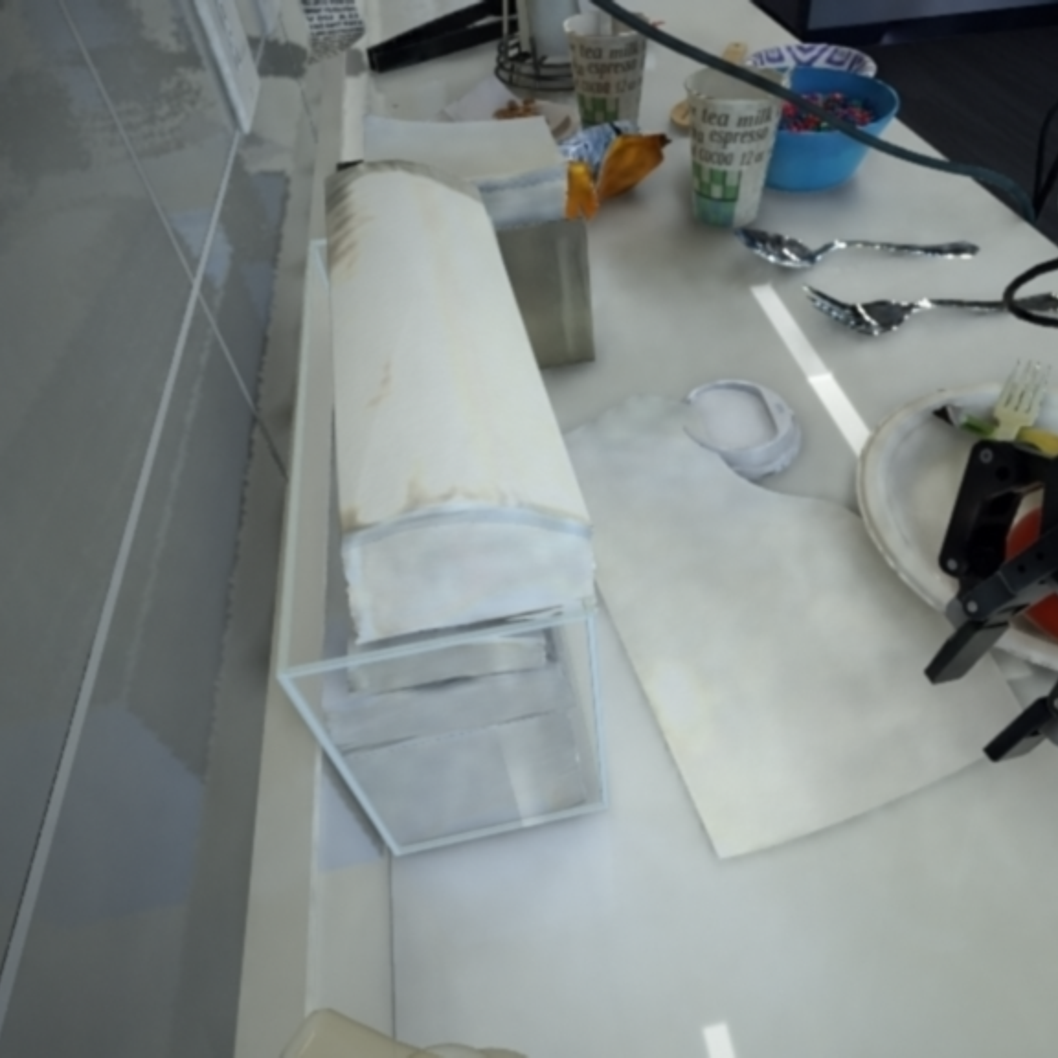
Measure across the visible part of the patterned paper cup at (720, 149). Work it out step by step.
True size: about 7.2 cm
Edge pixels: (690, 142), (769, 161)
Size in pixels = sqrt((769 - 690)^2 + (161 - 142)^2) = 81 px
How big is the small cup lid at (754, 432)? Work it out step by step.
True size: about 8.3 cm
Edge pixels: (696, 387), (791, 461)
Size in pixels = sqrt((791 - 696)^2 + (461 - 387)^2) = 120 px
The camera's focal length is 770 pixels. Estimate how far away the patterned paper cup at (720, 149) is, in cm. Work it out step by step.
Distance = focal length * true size / size in pixels = 770 * 7.2 / 81 = 68.4 cm
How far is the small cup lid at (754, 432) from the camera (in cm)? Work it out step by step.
Distance = focal length * true size / size in pixels = 770 * 8.3 / 120 = 53.3 cm
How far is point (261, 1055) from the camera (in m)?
0.207
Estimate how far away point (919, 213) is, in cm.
72.0
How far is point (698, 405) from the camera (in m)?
0.519
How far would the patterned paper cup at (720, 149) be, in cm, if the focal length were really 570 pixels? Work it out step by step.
Distance = focal length * true size / size in pixels = 570 * 7.2 / 81 = 50.7 cm
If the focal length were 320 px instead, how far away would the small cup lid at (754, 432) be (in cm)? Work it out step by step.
Distance = focal length * true size / size in pixels = 320 * 8.3 / 120 = 22.1 cm
